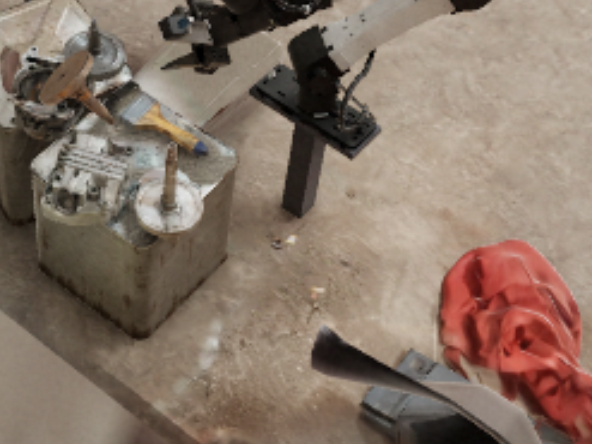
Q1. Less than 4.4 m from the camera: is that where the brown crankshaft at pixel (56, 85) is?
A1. yes

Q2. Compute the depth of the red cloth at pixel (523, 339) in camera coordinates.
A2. around 2.1 m

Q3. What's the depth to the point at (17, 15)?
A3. around 2.2 m

